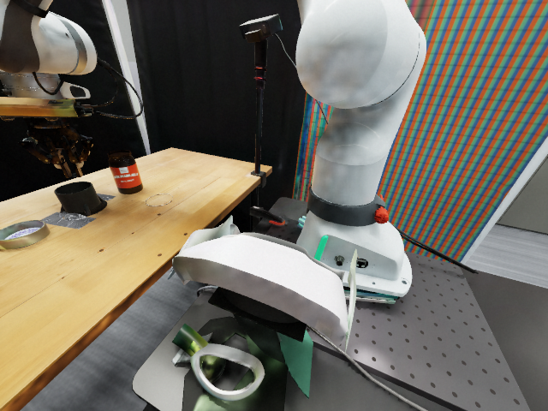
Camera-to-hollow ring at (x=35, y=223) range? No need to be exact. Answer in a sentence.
From the viewpoint of this photo, the hollow ring at (x=35, y=223) is 50 cm away.
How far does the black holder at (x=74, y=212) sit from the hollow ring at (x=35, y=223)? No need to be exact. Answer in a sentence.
The distance of the hollow ring at (x=35, y=223) from the black holder at (x=74, y=212) is about 7 cm.
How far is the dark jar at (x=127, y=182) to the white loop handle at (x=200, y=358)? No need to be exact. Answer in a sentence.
The direct distance between the dark jar at (x=127, y=182) and the white loop handle at (x=200, y=358) works out to 58 cm.
